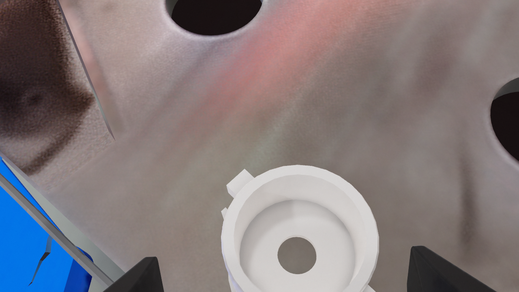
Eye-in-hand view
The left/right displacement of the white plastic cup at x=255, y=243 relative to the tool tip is 0.007 m to the left.
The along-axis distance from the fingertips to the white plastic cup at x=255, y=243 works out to 0.007 m.
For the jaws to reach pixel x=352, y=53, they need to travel 0.029 m to the right, 0.030 m up and 0.086 m forward.
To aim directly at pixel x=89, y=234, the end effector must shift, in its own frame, down.
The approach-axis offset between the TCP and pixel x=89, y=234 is 0.032 m.
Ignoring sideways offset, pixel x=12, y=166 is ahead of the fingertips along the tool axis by 0.052 m.
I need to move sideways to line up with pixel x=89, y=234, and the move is 0.060 m to the left.
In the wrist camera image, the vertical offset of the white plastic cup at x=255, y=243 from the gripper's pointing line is 0.003 m up.
